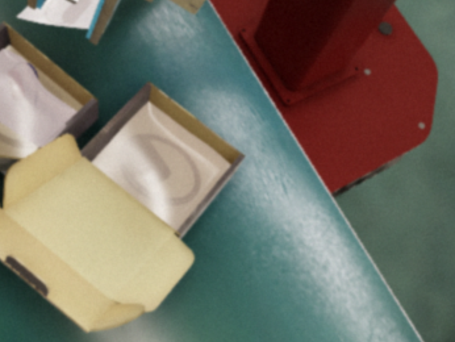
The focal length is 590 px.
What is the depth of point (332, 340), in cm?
48.7
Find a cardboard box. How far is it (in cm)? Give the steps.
Location: (41, 237)
Opposite edges: (46, 144), (191, 265)
Span in pixels = sqrt((191 - 46)^2 + (265 - 144)^2) = 189 px
Physical span: about 13.6 cm
Depth = focal length * physical span / span in pixels = 590 * 13.6 / 189 = 42.5 cm
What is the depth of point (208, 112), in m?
0.532
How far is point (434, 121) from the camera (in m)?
1.486
